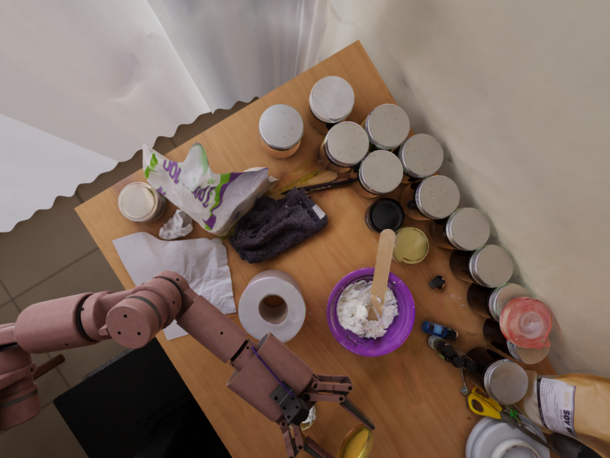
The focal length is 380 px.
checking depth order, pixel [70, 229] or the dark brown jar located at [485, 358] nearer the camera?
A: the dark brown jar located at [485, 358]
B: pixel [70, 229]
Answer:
A
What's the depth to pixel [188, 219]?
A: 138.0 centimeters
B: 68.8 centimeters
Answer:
B
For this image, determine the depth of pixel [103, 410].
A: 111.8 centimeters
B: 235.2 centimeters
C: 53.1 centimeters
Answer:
A
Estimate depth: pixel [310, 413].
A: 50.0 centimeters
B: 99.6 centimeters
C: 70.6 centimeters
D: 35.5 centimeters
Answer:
C
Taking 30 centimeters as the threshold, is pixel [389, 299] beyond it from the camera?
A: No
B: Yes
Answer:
B
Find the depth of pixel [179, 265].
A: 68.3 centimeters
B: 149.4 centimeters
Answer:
A
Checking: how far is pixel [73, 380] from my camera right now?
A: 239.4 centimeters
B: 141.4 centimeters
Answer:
B
